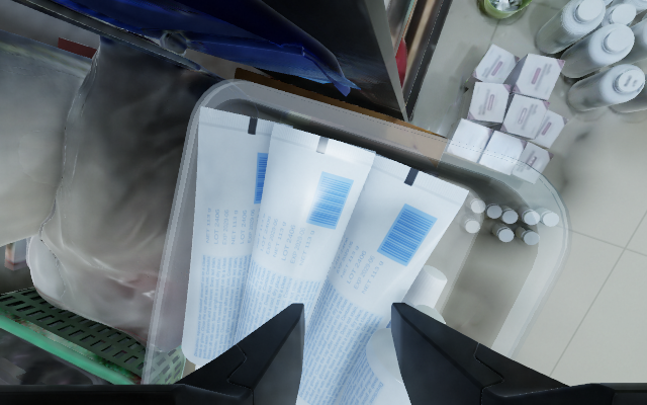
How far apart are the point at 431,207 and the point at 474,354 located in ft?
0.311

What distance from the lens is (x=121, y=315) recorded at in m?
0.266

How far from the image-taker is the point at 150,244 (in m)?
0.205

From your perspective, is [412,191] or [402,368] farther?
[412,191]

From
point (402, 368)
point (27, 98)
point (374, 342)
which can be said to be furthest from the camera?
point (27, 98)

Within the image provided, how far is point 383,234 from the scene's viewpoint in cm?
15.9

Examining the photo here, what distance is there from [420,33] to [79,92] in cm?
54.2

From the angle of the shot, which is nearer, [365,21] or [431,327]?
[431,327]

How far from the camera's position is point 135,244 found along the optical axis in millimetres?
198

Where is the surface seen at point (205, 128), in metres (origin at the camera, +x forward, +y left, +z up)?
(0.147, 0.056, 0.035)

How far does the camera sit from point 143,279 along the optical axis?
9.14 inches

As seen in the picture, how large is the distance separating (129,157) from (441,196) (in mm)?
179

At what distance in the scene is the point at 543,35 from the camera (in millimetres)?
888

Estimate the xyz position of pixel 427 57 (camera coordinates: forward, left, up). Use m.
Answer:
(0.916, -0.306, 0.429)

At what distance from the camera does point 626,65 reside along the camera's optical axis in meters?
0.753

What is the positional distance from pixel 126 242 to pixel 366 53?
0.198 meters

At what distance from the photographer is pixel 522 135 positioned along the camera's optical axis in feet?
2.648

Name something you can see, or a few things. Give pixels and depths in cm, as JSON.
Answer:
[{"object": "small white box", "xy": [483, 108], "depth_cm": 82.1}]
